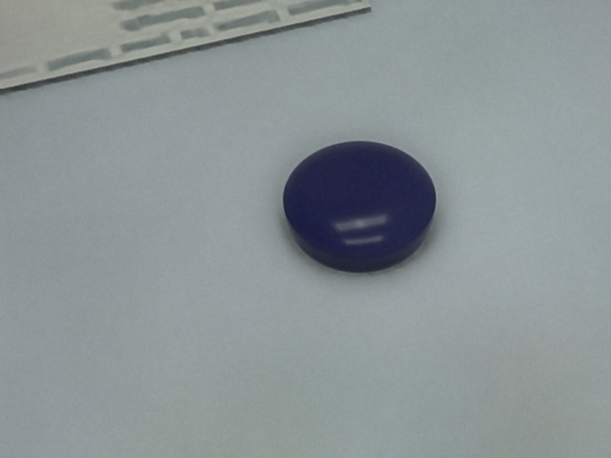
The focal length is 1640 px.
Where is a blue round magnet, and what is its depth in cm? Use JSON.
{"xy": [361, 202], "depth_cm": 31.4}
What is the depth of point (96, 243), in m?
0.322
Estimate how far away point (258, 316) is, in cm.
31.1
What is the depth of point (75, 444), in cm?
29.2
